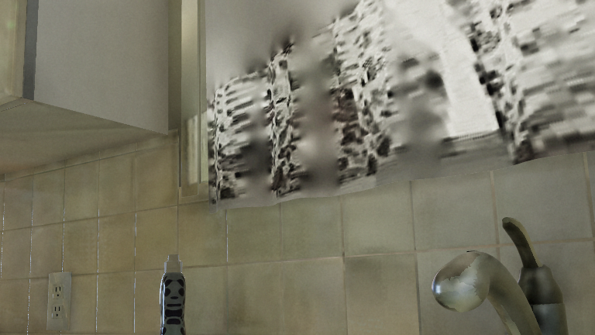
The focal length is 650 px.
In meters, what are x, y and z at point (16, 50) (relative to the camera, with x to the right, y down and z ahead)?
(-0.412, -0.171, 0.952)

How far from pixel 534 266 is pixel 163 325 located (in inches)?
19.89

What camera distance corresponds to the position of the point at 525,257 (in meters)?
0.723

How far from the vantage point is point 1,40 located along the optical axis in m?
0.968

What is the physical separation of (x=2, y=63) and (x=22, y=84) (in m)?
0.045

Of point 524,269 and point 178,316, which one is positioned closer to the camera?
point 524,269

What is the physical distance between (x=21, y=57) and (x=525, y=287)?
0.761m

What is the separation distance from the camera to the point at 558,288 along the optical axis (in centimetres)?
72.1

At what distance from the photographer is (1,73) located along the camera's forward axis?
0.954 metres

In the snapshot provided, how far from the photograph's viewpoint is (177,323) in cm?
91.3

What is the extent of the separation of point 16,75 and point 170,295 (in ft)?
1.280

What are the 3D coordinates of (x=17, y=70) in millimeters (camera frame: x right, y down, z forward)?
(-410, -141, 948)

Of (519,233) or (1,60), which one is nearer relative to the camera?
(519,233)

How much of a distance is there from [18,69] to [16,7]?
96mm

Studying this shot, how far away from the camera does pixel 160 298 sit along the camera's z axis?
0.934 metres

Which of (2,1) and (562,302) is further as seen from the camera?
(2,1)

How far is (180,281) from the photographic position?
3.039 ft

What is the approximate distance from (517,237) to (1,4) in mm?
809

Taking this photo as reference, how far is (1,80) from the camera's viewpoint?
953 mm

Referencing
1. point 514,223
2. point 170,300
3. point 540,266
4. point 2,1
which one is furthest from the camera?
point 2,1

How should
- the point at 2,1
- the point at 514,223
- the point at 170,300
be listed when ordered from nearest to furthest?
the point at 514,223 → the point at 170,300 → the point at 2,1

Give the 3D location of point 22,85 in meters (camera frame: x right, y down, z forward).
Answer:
(-0.404, -0.120, 0.951)

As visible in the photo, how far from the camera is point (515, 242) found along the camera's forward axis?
711 mm
